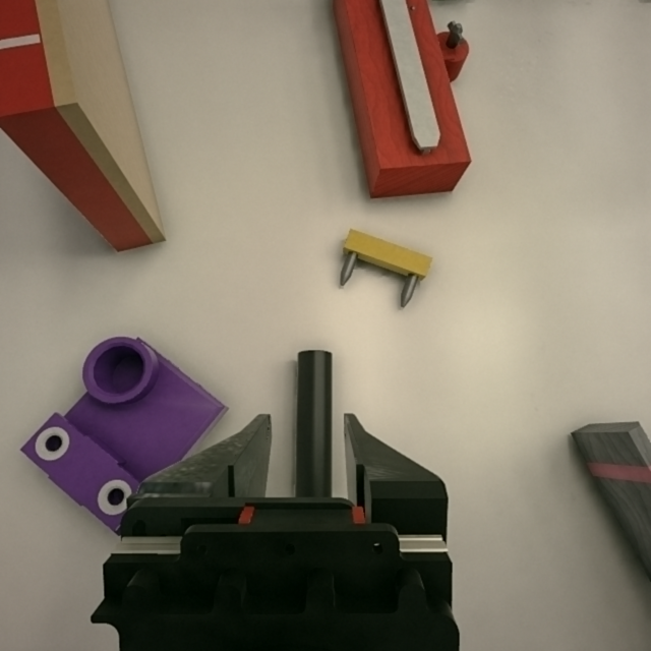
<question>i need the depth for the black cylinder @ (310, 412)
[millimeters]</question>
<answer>216 millimeters</answer>
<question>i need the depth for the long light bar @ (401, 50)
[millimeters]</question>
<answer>260 millimeters</answer>
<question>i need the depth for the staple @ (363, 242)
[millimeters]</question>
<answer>252 millimeters</answer>
